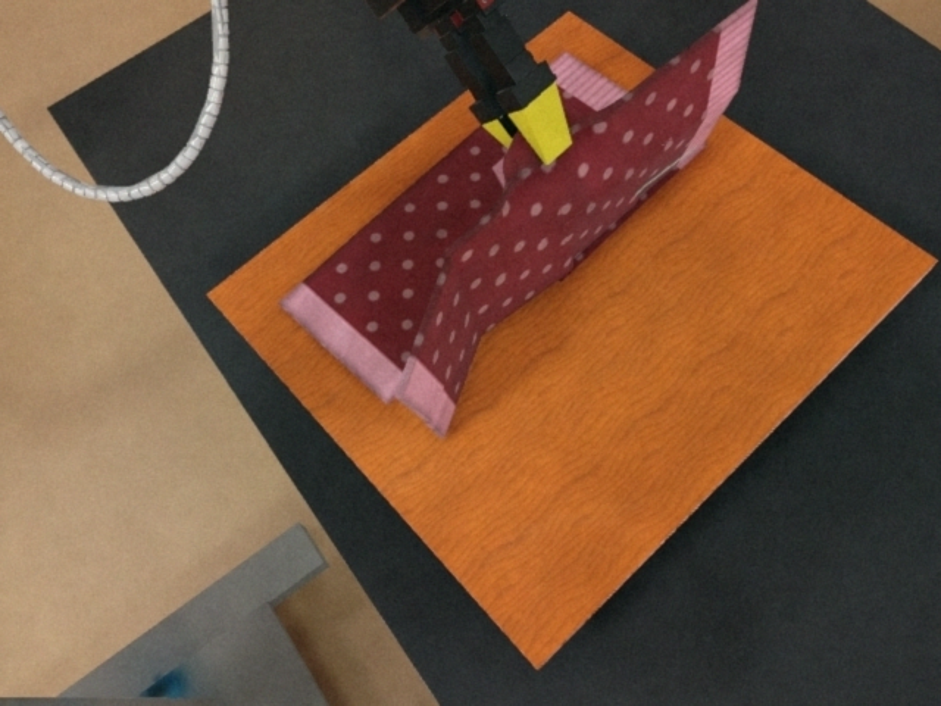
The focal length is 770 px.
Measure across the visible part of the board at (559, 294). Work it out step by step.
True size ≈ 38.9 cm
Edge pixels: (372, 482), (732, 122)
Size in pixels = √((732 - 372)² + (482 - 122)²) = 509 px
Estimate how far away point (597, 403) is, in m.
0.52
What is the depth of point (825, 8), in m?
0.74
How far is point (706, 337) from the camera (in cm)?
53.4
